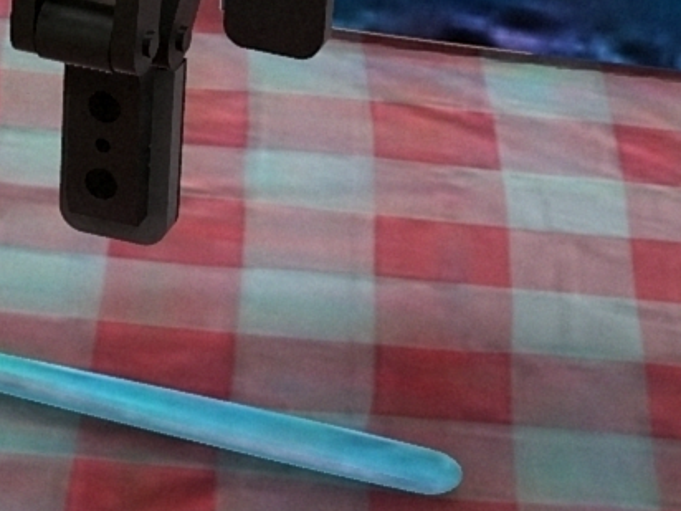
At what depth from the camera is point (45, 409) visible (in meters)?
0.812

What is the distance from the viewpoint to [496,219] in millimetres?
903

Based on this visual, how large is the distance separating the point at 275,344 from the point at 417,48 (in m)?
0.158

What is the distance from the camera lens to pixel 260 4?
0.798m

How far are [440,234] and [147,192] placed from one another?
18.7cm

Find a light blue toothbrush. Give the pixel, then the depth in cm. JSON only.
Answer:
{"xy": [359, 457], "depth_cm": 79.0}

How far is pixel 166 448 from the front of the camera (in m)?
0.803

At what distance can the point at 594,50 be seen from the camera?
97.4 cm

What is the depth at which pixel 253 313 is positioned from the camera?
85.5 centimetres

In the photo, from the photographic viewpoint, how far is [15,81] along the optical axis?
37.20 inches

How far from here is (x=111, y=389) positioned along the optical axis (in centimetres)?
80.3

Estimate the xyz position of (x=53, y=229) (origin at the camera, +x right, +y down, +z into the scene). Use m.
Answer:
(-0.067, -0.006, 0.881)

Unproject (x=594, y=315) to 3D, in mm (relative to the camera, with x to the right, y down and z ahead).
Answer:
(58, 14, 867)
